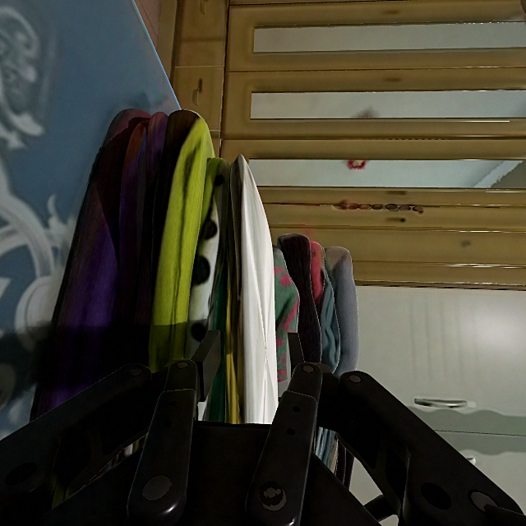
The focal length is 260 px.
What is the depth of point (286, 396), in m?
0.086
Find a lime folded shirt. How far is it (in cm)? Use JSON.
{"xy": [176, 205], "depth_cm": 17.7}
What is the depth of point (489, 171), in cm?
98.7
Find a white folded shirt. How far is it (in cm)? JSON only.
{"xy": [254, 243], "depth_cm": 22.8}
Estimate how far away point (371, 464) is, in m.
0.092
